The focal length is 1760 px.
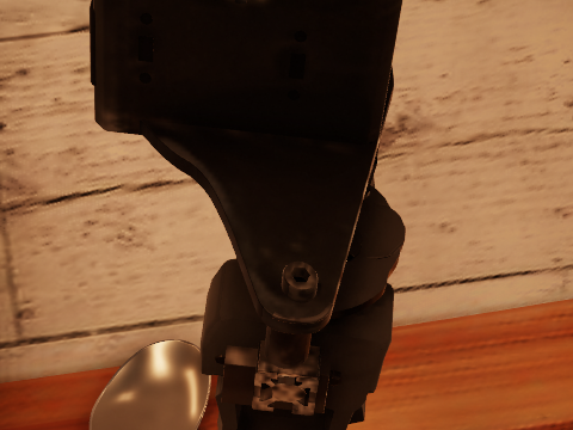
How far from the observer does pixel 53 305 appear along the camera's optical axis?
0.503m

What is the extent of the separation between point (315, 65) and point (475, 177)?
0.235 metres

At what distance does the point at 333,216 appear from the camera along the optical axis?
275mm

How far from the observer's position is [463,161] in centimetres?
49.7

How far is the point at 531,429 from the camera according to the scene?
0.501 metres

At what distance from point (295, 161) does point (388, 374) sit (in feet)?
0.805

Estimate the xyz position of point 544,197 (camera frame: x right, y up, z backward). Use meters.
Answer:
(0.076, 0.005, -0.512)

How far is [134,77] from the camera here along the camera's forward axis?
27.8 cm

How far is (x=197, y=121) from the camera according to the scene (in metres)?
0.284

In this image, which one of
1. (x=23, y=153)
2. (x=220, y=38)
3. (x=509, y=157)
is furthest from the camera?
(x=509, y=157)

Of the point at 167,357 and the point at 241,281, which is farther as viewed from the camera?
the point at 167,357

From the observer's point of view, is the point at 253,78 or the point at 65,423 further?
the point at 65,423

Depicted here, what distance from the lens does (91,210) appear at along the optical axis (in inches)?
19.03

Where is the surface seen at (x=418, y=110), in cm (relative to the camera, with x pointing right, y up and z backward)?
(3.6, 2.9, -48.2)

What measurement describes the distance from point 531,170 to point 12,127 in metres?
0.149

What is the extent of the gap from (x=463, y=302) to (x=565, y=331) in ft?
0.105

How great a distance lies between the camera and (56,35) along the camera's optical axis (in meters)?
0.445

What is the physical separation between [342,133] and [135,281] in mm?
228

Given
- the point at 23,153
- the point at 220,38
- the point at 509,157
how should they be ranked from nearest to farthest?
the point at 220,38, the point at 23,153, the point at 509,157

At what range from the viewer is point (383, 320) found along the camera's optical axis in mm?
281

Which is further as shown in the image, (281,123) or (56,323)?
(56,323)

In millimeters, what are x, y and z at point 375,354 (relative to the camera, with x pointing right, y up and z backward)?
(14, -22, -280)

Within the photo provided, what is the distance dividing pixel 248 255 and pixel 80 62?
0.635 ft
